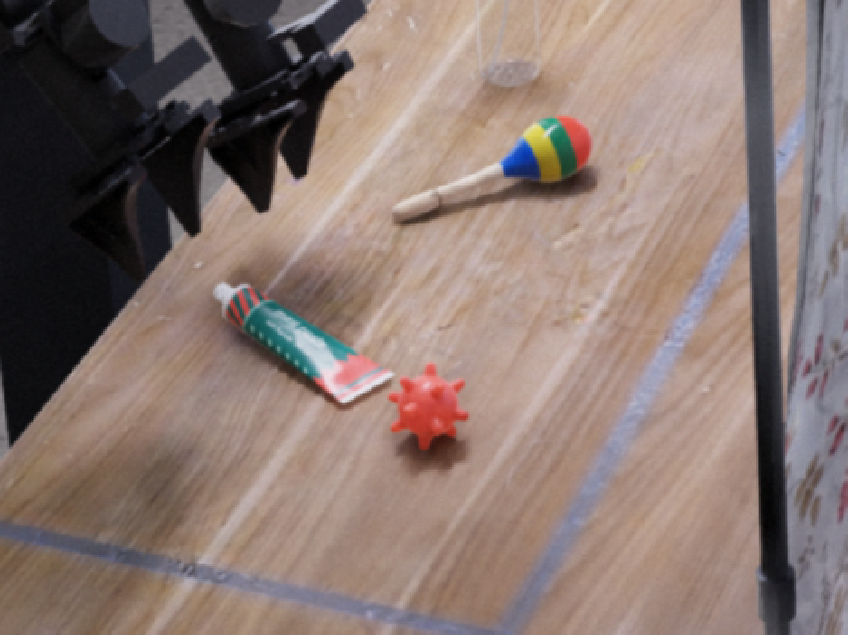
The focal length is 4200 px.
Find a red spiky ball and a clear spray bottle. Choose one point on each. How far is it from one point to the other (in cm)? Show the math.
Red spiky ball: pixel (418, 404), depth ≈ 346.5 cm
Clear spray bottle: pixel (503, 58), depth ≈ 393.7 cm
Difference across the image ≈ 31.6 cm
Depth difference = 393.7 − 346.5 = 47.2 cm
Total distance = √(difference across the image² + depth difference²) = √(31.6² + 47.2²) = 56.8 cm
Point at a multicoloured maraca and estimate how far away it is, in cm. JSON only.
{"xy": [559, 152], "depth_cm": 378.4}
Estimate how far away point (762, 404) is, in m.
2.814
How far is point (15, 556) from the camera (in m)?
3.406
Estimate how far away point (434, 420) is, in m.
3.463
